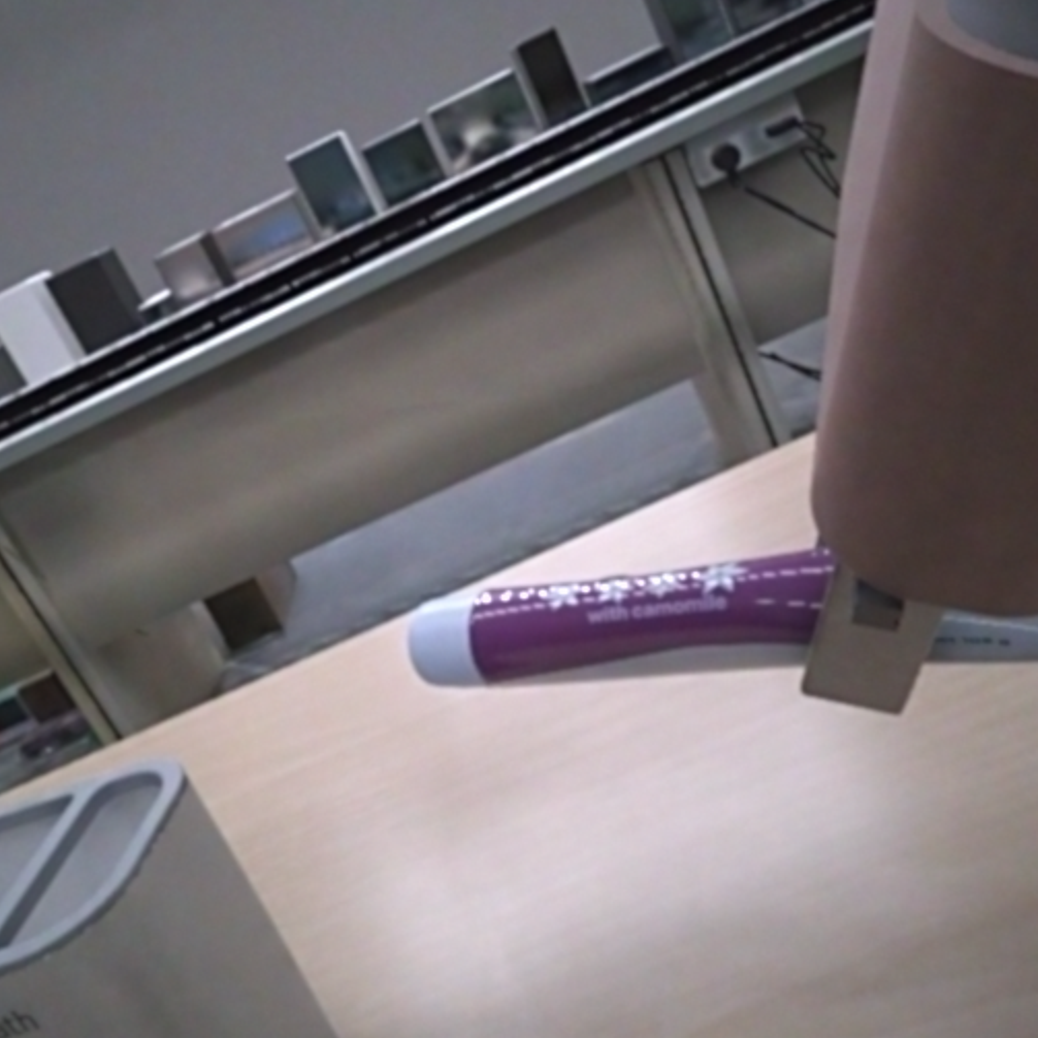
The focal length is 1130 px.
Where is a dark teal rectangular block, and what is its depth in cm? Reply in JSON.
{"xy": [335, 188], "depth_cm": 171.3}
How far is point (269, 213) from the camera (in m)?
1.72
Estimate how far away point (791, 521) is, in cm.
53.1
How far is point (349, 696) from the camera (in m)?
0.57
